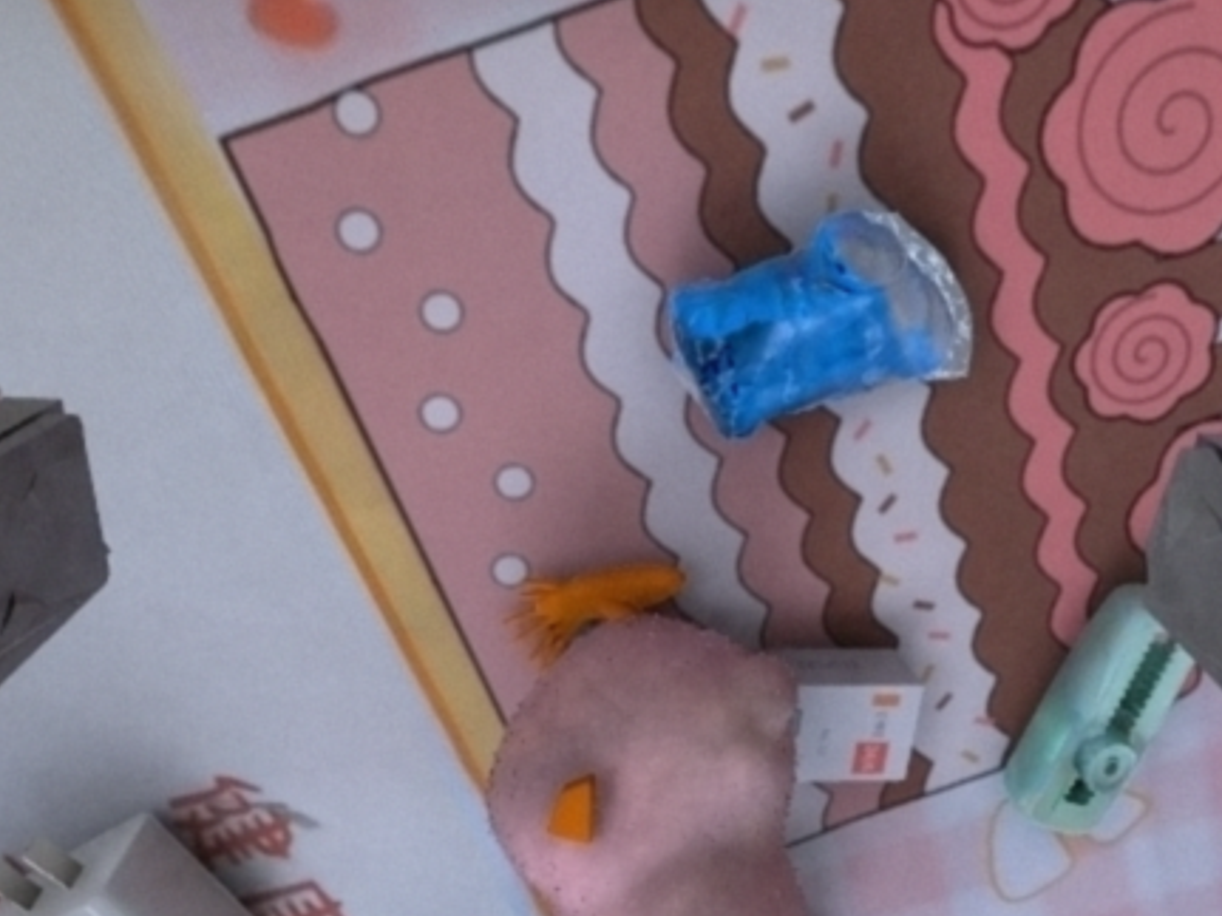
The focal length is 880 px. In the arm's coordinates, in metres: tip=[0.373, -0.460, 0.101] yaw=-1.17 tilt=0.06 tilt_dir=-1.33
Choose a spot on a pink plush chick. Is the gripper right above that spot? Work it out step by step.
Pink plush chick: at (707, 883)
Going straight down, the gripper lands at: (604, 242)
Error right in the image ≈ 0.019 m
Error up in the image ≈ -0.105 m
Image right, in the arm's axes = (cos(yaw), sin(yaw)) = (cos(-1.17), sin(-1.17)) = (0.390, -0.921)
Image up, in the arm's axes = (-sin(yaw), cos(yaw)) = (0.921, 0.390)
Move = error right × image right + error up × image up = 0.019 × (0.390, -0.921) + (-0.105) × (0.921, 0.390) = (-0.089, -0.058) m
New position = tip + move = (0.373, -0.460) + (-0.089, -0.058) = (0.284, -0.518) m
Distance to move = √((-0.089)² + (-0.058)²) = 0.106 m
Lined up (within 0.02 m)? 0.106 ≥ 0.02, so no
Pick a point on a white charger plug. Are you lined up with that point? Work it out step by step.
White charger plug: at (143, 897)
Going straight down, the gripper lands at: (604, 242)
Error right in the image ≈ -0.104 m
Error up in the image ≈ -0.151 m
Image right, in the arm's axes = (cos(yaw), sin(yaw)) = (cos(-1.17), sin(-1.17)) = (0.390, -0.921)
Image up, in the arm's axes = (-sin(yaw), cos(yaw)) = (0.921, 0.390)
Move = error right × image right + error up × image up = -0.104 × (0.390, -0.921) + (-0.151) × (0.921, 0.390) = (-0.180, 0.037) m
New position = tip + move = (0.373, -0.460) + (-0.180, 0.037) = (0.193, -0.423) m
Distance to move = √((-0.180)² + 0.037²) = 0.184 m
Lined up (within 0.02 m)? 0.184 ≥ 0.02, so no
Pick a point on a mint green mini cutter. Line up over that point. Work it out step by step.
Mint green mini cutter: at (1084, 772)
Going straight down, the gripper lands at: (604, 242)
Error right in the image ≈ 0.118 m
Error up in the image ≈ -0.123 m
Image right, in the arm's axes = (cos(yaw), sin(yaw)) = (cos(-1.17), sin(-1.17)) = (0.390, -0.921)
Image up, in the arm's axes = (-sin(yaw), cos(yaw)) = (0.921, 0.390)
Move = error right × image right + error up × image up = 0.118 × (0.390, -0.921) + (-0.123) × (0.921, 0.390) = (-0.067, -0.157) m
New position = tip + move = (0.373, -0.460) + (-0.067, -0.157) = (0.306, -0.617) m
Distance to move = √((-0.067)² + (-0.157)²) = 0.171 m
Lined up before the move (within 0.02 m)? 0.171 ≥ 0.02, so no
